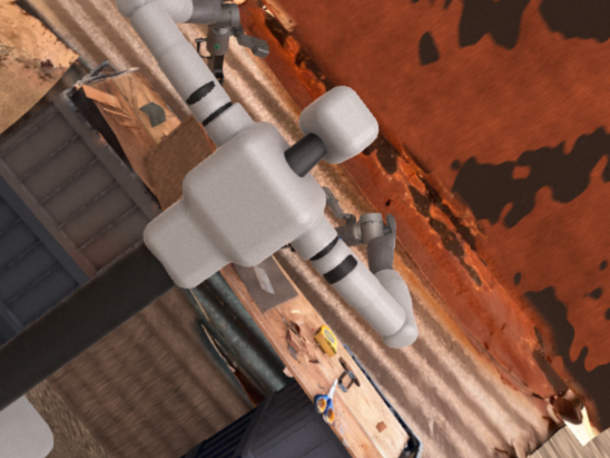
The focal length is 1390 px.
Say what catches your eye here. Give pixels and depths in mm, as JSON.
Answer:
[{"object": "yellow tape measure", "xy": [324, 340], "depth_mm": 3793}, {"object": "large dark sandpaper sheet", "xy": [281, 291], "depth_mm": 3827}, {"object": "light wooden strip", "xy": [115, 104], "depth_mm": 3650}]

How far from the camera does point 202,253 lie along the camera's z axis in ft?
10.33

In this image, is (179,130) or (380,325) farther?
(179,130)

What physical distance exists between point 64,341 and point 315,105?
0.84 metres

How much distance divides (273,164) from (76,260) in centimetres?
83.3

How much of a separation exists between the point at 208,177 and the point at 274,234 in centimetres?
19.1

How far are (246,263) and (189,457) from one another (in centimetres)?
118.4

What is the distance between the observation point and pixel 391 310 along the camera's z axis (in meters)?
3.26

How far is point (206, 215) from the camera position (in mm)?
3096

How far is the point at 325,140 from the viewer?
3.09 metres

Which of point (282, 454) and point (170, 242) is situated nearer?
point (170, 242)

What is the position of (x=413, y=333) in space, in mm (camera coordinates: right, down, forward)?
(259, 250, 3319)

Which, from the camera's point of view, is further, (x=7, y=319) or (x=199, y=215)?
(x=7, y=319)

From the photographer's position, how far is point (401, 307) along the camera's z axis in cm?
331.4

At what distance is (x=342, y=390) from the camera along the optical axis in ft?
12.40

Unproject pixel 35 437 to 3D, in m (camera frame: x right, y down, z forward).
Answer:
(-0.704, 0.543, 3.627)

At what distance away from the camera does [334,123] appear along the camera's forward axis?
3.05m

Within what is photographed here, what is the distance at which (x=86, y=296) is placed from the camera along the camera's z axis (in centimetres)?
327.3
